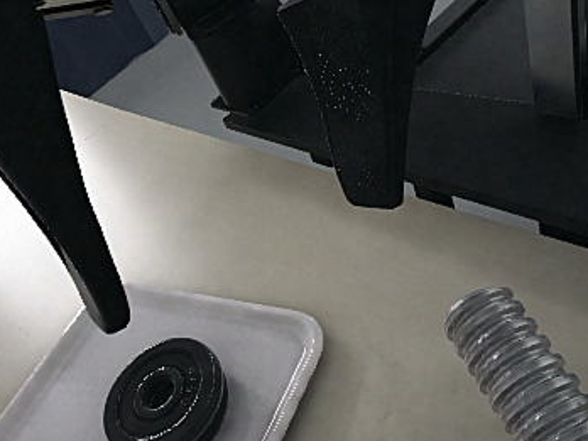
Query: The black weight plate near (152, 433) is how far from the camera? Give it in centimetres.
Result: About 33.4 centimetres.
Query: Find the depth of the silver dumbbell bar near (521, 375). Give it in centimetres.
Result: About 14.8 centimetres.
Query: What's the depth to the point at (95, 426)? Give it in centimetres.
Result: About 39.1 centimetres.
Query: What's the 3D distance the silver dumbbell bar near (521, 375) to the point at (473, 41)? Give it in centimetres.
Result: About 48.7 centimetres.
